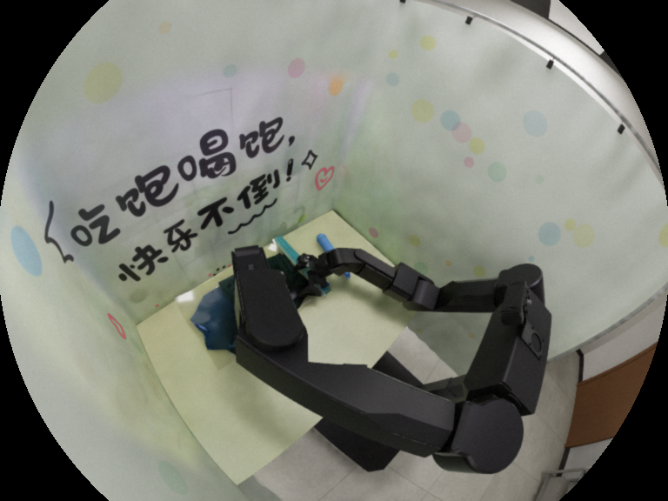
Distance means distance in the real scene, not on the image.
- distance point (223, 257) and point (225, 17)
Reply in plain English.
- The distance separating point (223, 257) and point (225, 17) is roughly 69.7 cm.
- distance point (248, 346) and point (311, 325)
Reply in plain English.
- The distance separating point (248, 346) and point (311, 325) is roughly 48.9 cm.
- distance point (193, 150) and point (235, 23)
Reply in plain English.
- The distance separating point (193, 150) and point (235, 23) is roughly 28.3 cm.
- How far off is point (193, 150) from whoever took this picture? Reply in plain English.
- In this image, the depth of point (193, 150) is roughly 40.8 cm.
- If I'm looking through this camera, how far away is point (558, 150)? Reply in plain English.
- From the viewpoint of this photo, point (558, 150) is 35.3 cm away.
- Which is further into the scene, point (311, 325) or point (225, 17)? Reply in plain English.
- Comparing point (225, 17) and point (311, 325), the more distant object is point (311, 325).
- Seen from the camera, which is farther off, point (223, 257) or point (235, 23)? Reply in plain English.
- From the camera's viewpoint, the farther of point (223, 257) and point (235, 23) is point (223, 257).
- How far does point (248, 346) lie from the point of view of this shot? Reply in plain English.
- Relative to the camera, point (248, 346) sits at a depth of 27.4 cm.
